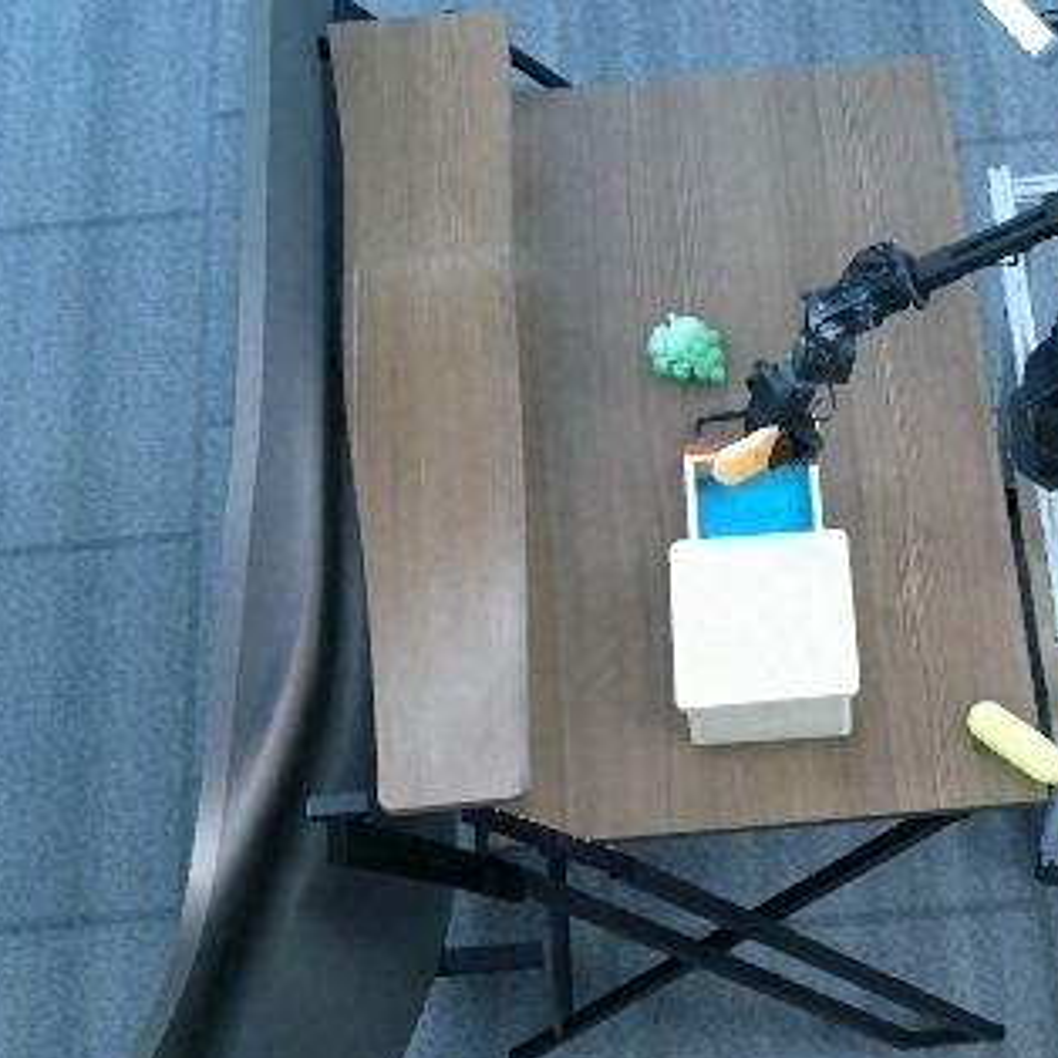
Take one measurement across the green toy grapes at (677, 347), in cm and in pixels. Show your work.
True span ~ 6.4 cm
Edge pixels: (647, 347), (716, 347)
Span in the image = 716 - 647 = 69 px
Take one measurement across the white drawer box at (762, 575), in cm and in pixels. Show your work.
True span ~ 15.0 cm
Edge pixels: (670, 579), (848, 572)
Span in the image = sqrt((848 - 670)**2 + (579 - 572)**2) = 178 px
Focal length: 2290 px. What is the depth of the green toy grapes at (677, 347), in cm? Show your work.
Depth = focal length * true span / span in the image = 2290 * 6.4 / 69 = 212.4 cm
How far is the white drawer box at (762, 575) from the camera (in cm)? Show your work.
Depth = focal length * true span / span in the image = 2290 * 15.0 / 178 = 193.0 cm
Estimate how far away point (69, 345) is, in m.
3.059
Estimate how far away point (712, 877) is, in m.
2.677
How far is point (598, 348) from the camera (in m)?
2.167
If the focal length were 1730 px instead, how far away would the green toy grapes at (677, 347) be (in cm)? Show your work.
Depth = focal length * true span / span in the image = 1730 * 6.4 / 69 = 160.5 cm
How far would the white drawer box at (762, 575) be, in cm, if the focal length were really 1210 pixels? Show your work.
Depth = focal length * true span / span in the image = 1210 * 15.0 / 178 = 102.0 cm
